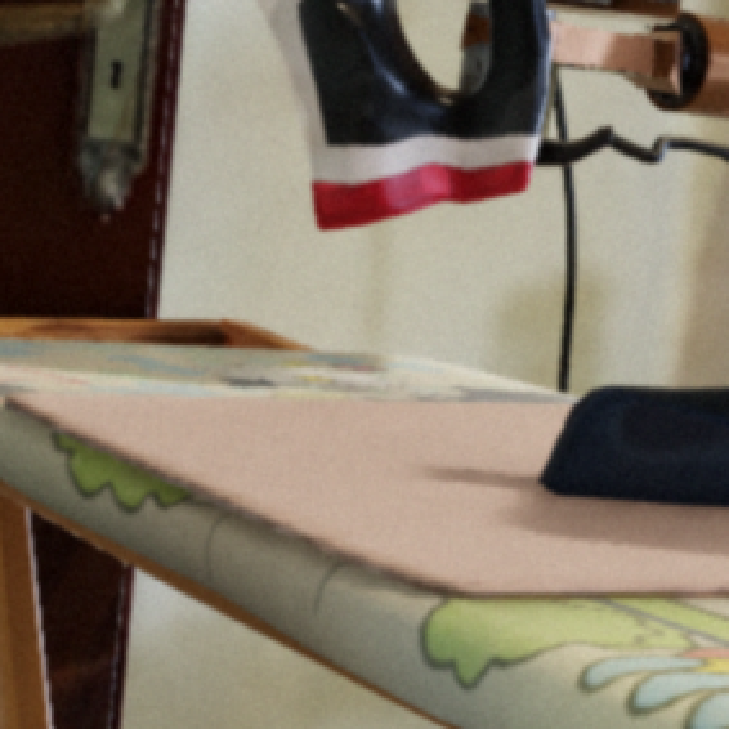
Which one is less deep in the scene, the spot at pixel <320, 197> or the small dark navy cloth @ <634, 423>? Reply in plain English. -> The closer one is the small dark navy cloth @ <634, 423>.
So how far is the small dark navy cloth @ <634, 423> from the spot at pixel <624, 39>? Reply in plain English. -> About 59.9 cm, straight-line.
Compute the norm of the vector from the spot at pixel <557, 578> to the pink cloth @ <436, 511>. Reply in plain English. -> About 9.9 cm, straight-line.
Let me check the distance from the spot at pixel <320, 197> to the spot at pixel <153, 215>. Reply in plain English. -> I get 42.5 cm.
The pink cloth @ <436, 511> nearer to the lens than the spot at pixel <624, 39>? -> yep
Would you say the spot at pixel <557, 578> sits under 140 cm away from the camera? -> yep
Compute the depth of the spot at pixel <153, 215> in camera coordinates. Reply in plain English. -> Somewhere near 145.3 cm.
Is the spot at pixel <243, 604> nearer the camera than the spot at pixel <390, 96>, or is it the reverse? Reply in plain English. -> The spot at pixel <243, 604> is closer.
